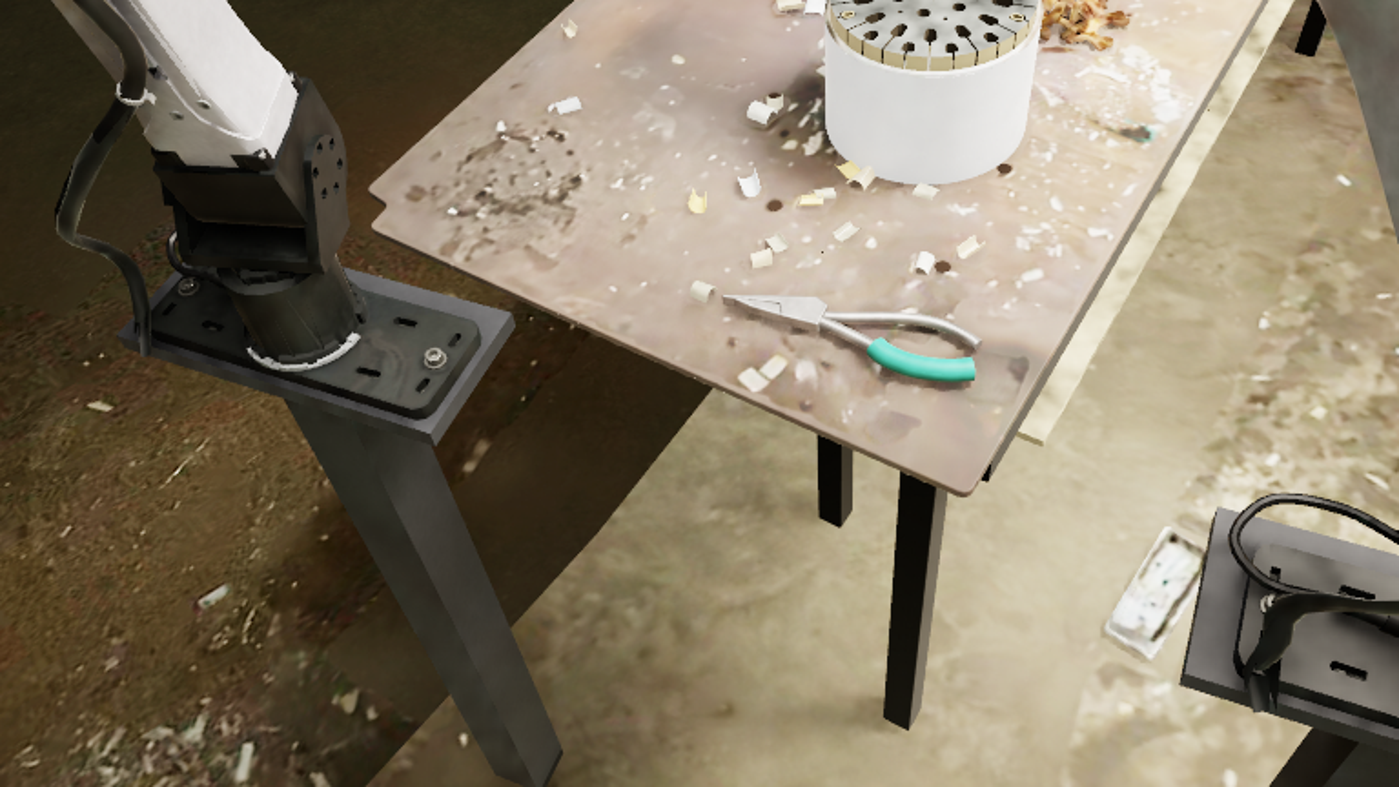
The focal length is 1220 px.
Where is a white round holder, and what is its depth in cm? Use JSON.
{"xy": [888, 135], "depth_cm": 75.4}
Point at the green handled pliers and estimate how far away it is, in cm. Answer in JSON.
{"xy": [913, 365], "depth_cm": 67.0}
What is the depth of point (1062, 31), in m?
0.86
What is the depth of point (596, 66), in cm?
88.5
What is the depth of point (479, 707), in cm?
109.0
